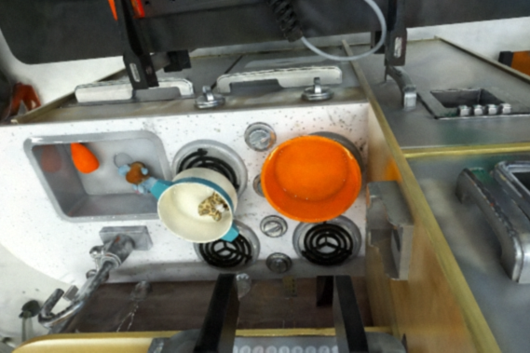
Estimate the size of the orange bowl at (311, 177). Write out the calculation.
True size ≈ 15.8 cm
Edges: (260, 178), (361, 178)
Size in pixels = 361 - 260 = 101 px
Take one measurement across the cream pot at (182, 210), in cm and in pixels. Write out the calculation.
True size ≈ 12.8 cm
Edges: (157, 207), (236, 203)
Size in pixels = √((236 - 157)² + (207 - 203)²) = 79 px
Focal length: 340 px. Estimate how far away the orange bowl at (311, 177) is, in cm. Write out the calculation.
Distance from the camera = focal length · true size / size in pixels = 340 · 15.8 / 101 = 53.2 cm
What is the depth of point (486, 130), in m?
0.418
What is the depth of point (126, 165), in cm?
66.8
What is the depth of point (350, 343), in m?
0.106
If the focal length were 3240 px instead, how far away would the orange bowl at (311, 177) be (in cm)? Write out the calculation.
Distance from the camera = focal length · true size / size in pixels = 3240 · 15.8 / 101 = 506.9 cm
